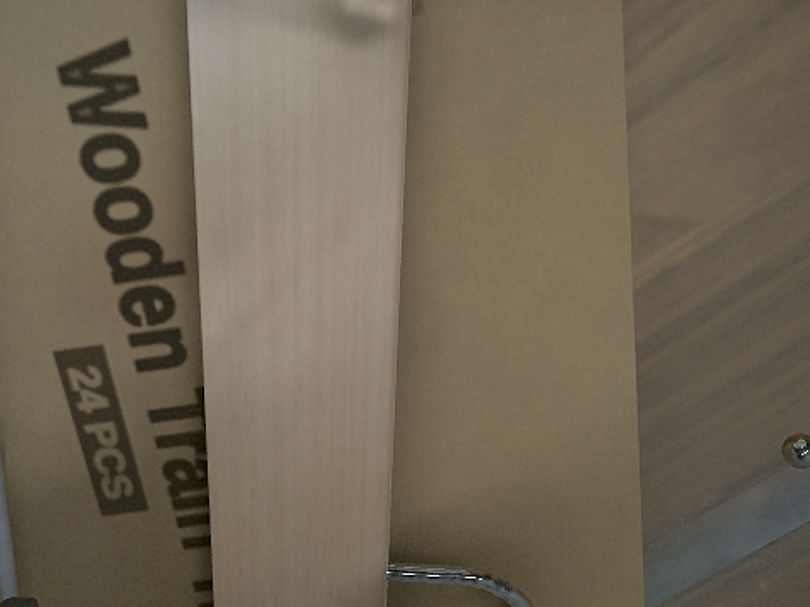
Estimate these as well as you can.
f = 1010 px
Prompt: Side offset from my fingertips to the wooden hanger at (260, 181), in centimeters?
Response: Left 0.9 centimetres.

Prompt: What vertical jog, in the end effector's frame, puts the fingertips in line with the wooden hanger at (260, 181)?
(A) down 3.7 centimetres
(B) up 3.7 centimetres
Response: B

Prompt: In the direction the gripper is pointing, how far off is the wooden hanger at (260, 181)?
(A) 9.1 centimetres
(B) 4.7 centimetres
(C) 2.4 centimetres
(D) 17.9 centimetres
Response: B

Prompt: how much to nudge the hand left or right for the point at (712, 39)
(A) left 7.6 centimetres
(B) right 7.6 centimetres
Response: B

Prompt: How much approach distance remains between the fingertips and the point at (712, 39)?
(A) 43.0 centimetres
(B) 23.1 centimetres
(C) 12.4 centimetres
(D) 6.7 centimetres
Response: C

